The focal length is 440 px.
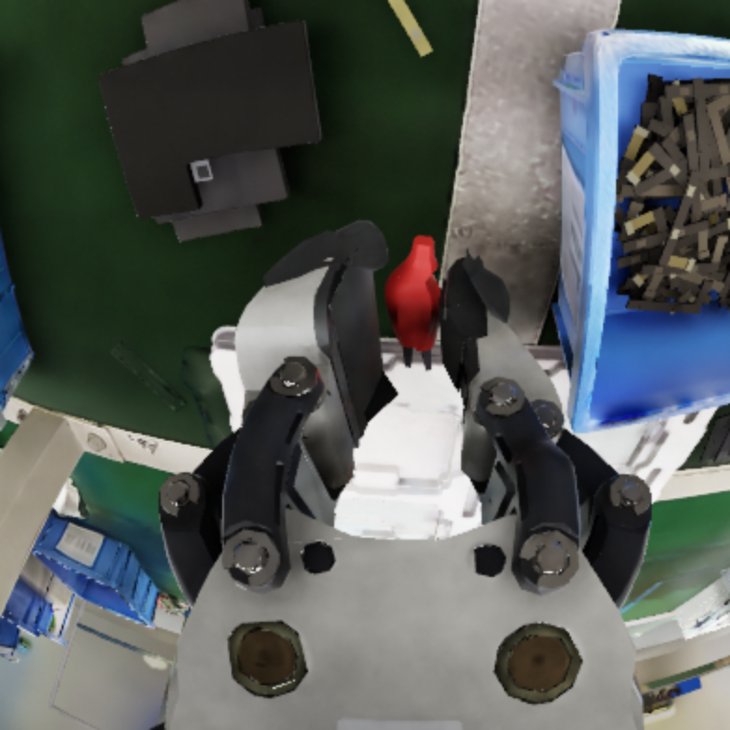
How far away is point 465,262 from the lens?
11.1 centimetres

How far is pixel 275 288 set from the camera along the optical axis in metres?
0.086

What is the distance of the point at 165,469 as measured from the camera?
1.028ft

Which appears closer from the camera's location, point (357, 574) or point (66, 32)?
point (357, 574)

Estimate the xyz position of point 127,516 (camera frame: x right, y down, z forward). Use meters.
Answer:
(-0.243, 0.162, 0.398)

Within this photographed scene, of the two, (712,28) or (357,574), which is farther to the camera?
(712,28)

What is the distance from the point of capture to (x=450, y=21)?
113 millimetres

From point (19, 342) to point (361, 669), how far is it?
0.293 meters

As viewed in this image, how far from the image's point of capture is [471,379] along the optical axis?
9.4 centimetres

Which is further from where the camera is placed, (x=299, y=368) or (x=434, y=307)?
(x=434, y=307)

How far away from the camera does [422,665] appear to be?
0.054m

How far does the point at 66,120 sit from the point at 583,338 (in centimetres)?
22.7

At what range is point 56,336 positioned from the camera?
23.8 cm

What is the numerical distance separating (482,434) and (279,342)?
0.143 feet

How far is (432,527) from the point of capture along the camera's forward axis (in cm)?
31.7

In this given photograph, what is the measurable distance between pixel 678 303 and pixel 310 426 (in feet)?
0.534

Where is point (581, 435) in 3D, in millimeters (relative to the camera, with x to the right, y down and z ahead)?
(124, 45, 236)
